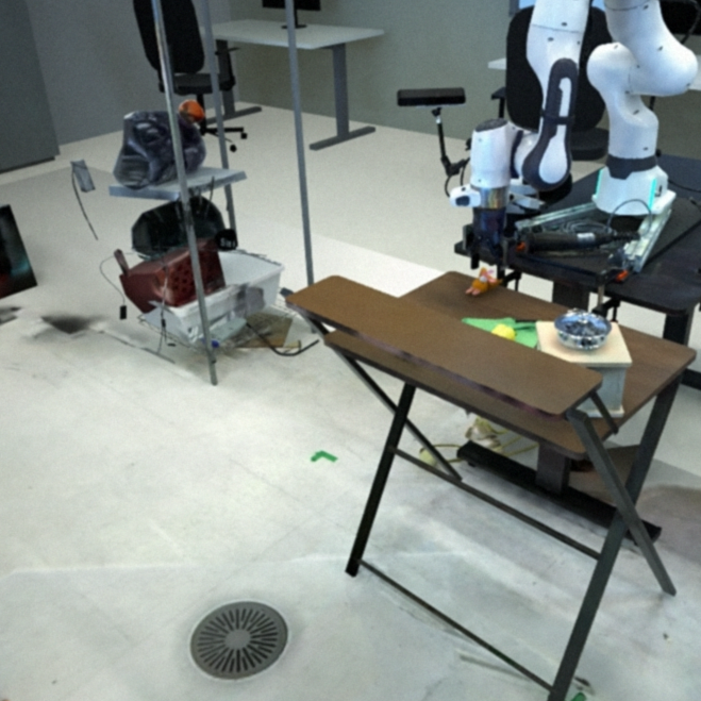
Which object, the black cylinder at (535, 244) or the silver pot lid at (593, 327), has more distance to the camera?

the black cylinder

Camera distance of the spot at (259, 438)?

8.6 feet

Along the viewing direction, how far away is the spot at (203, 622)?

6.4 feet

Determine the distance from the silver pot lid at (593, 327) to the black cylinder at (535, 244).

1.8 feet

